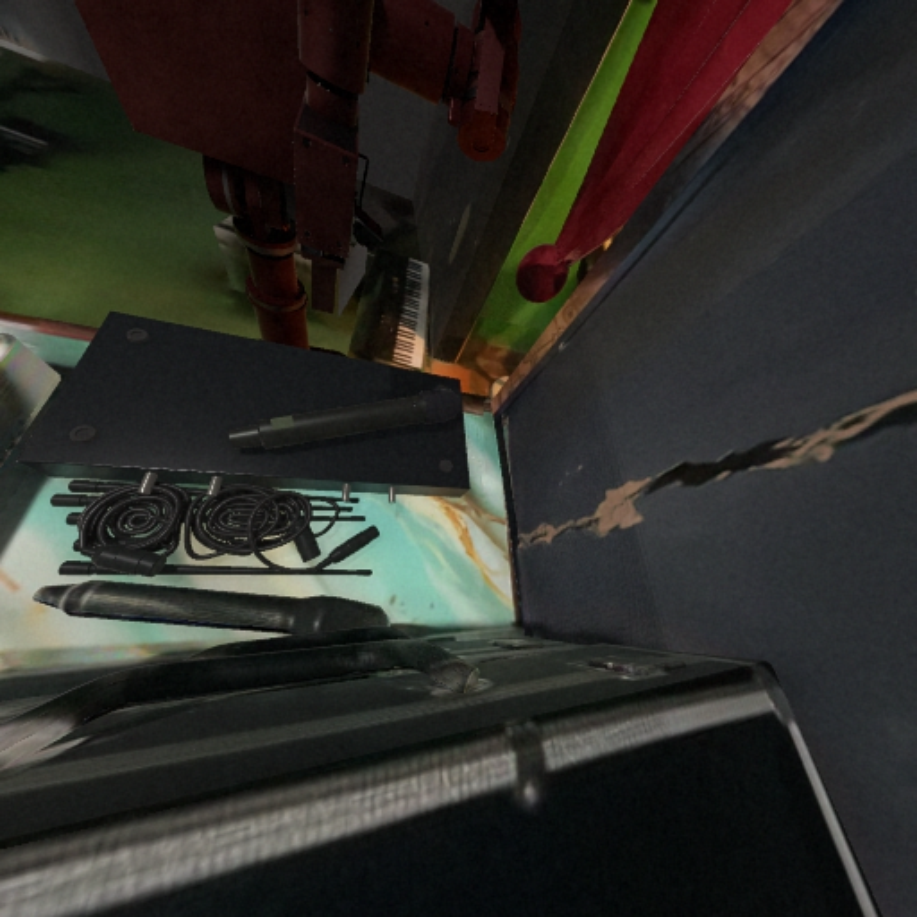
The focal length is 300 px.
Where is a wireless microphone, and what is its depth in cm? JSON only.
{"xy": [273, 434], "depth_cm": 36.9}
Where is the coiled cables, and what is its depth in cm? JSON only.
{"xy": [291, 500], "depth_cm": 39.5}
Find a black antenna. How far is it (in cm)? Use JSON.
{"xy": [230, 572], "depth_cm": 35.1}
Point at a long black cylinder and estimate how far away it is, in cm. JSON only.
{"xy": [242, 611], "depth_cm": 32.1}
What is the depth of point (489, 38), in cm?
43.9
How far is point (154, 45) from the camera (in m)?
0.40
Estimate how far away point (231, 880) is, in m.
0.09
